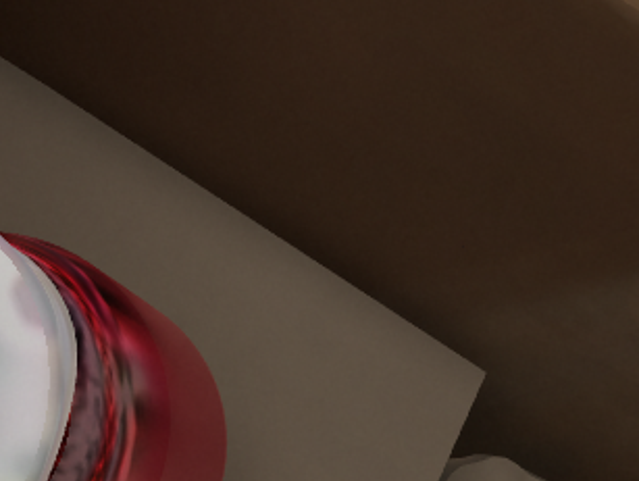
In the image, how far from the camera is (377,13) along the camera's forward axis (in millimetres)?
454

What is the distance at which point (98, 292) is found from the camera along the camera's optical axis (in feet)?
1.30

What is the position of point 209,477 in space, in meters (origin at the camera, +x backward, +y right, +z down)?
(-0.437, -0.013, 0.029)

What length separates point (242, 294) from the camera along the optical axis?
489mm

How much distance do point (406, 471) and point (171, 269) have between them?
4.2cm

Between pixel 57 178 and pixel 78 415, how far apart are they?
0.11 m

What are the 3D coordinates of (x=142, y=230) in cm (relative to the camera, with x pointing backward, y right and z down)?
(-48.6, -2.4, -0.1)

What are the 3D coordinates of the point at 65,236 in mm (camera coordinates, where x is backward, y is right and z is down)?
(-480, -34, -1)

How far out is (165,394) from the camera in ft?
1.32

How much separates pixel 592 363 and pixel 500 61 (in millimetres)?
60

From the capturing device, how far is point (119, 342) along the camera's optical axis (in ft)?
1.28

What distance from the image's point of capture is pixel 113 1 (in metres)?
0.47

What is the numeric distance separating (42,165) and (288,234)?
3.6 centimetres

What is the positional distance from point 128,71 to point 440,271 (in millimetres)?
51

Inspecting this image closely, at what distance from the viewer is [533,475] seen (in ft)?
1.69

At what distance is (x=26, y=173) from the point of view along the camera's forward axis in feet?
1.58

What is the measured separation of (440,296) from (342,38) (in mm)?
51

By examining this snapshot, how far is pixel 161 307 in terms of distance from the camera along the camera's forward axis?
0.48m
